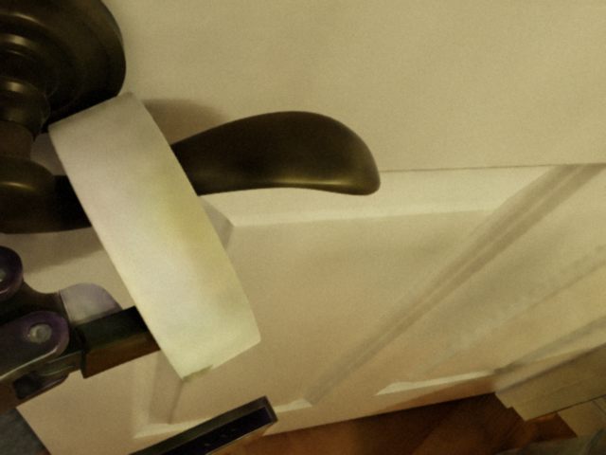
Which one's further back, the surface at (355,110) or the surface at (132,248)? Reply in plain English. The surface at (355,110) is deeper.
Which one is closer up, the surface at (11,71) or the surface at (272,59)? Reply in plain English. Pretty sure it's the surface at (11,71).
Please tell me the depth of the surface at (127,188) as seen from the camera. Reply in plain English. 13.5 cm.
